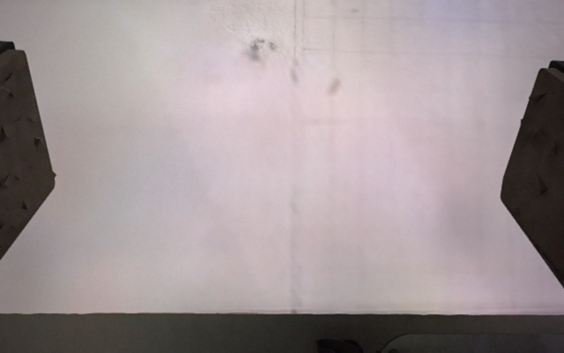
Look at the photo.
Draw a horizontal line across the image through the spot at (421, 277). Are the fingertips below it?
no
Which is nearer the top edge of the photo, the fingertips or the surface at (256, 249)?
the fingertips
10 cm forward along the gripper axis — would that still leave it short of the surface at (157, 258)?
yes
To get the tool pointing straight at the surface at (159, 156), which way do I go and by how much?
7.7 cm left, 11.4 cm down
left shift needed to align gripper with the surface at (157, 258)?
yes
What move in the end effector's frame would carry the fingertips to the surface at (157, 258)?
7.8 cm left, 16.7 cm down, 16.7 cm forward
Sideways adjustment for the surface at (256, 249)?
1.5 cm left
